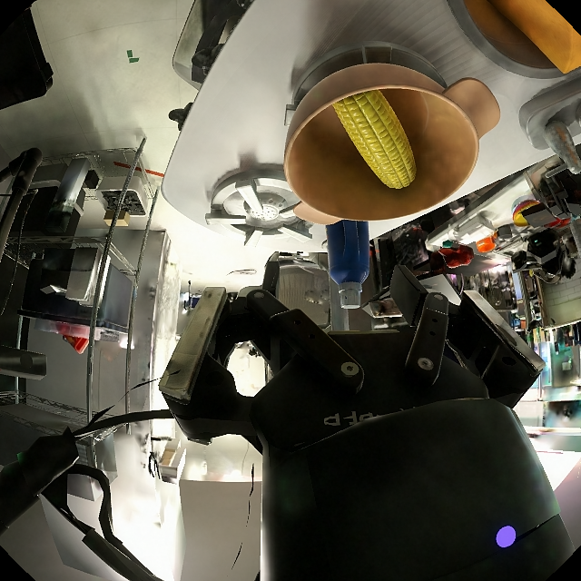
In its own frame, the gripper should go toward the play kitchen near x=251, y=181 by 67 mm to the left and 44 mm up.
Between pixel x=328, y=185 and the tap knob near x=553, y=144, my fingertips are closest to pixel x=328, y=185.
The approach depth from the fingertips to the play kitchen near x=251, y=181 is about 104 mm.
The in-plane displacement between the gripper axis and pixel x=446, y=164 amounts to 80 mm to the right and 75 mm up.
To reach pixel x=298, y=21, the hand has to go left.
